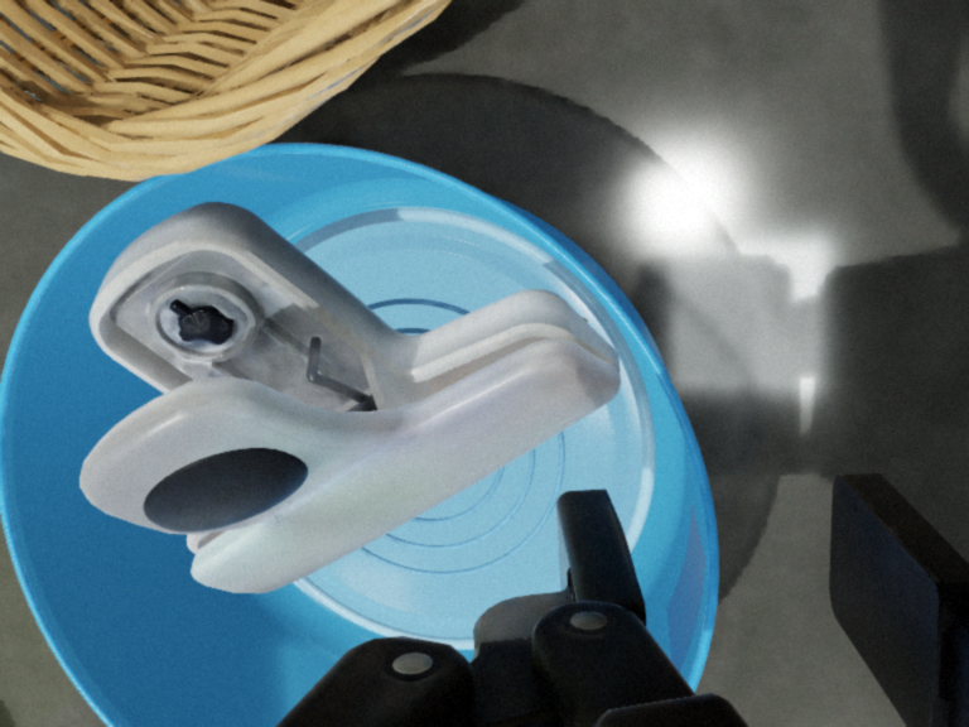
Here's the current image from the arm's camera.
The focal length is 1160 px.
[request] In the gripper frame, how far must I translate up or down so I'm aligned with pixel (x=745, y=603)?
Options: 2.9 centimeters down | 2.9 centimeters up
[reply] 2.9 centimeters down
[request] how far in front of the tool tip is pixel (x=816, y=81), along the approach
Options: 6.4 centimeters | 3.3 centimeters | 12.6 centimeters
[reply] 3.3 centimeters
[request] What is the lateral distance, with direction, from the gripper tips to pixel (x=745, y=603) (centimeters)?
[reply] 1.4 centimeters right
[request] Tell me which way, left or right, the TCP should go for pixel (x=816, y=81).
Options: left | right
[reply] right
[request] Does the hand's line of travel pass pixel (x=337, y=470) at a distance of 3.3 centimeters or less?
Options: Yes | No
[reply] No
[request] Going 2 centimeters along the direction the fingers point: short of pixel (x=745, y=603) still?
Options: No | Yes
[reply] Yes
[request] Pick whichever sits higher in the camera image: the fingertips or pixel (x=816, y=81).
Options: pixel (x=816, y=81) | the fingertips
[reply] pixel (x=816, y=81)
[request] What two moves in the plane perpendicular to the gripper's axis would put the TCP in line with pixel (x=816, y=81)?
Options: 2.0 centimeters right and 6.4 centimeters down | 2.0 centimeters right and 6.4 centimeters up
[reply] 2.0 centimeters right and 6.4 centimeters up
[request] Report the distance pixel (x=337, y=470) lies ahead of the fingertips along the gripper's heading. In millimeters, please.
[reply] 12 millimeters
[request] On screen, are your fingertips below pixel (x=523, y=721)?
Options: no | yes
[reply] no
